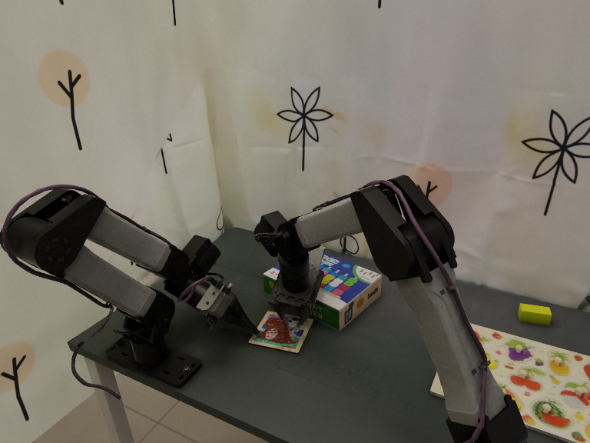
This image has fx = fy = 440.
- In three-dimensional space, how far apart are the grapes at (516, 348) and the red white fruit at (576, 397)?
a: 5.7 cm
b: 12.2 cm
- b
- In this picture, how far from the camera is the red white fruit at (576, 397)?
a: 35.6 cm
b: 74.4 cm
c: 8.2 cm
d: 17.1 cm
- b
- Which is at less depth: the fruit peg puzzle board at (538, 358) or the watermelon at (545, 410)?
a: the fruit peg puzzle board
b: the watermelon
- b
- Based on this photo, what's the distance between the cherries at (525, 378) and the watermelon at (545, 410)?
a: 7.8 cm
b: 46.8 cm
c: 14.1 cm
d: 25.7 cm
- a
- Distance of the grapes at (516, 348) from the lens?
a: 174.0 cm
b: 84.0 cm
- b
